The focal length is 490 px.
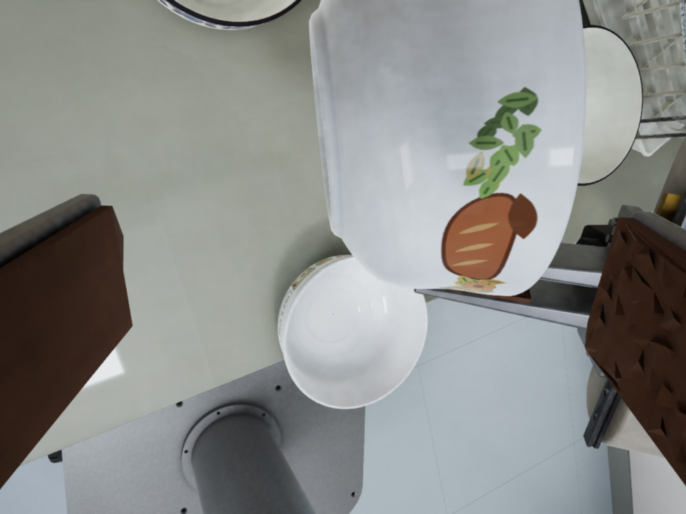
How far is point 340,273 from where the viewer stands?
1.573 ft

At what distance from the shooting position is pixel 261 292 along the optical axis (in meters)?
0.457

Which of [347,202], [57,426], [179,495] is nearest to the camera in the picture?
[347,202]

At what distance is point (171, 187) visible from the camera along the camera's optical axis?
40.8cm

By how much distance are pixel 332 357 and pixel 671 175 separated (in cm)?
34.7

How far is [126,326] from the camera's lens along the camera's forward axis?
90mm

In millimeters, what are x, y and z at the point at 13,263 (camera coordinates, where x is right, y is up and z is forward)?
(-42, -1, 61)

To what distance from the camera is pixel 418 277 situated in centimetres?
16.5

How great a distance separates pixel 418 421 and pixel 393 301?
48.12 inches

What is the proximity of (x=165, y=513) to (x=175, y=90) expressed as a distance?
0.827 m

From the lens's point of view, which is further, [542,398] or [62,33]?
[542,398]

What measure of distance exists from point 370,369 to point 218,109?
0.282m

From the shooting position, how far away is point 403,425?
157.2cm

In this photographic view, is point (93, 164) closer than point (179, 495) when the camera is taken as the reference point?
Yes

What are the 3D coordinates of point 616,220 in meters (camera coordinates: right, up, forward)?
(0.118, 0.016, 0.216)

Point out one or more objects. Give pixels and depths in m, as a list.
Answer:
- white bowl (346,359): 0.495 m

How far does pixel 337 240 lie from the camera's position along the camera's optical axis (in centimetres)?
48.1

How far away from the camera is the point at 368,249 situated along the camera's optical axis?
164mm
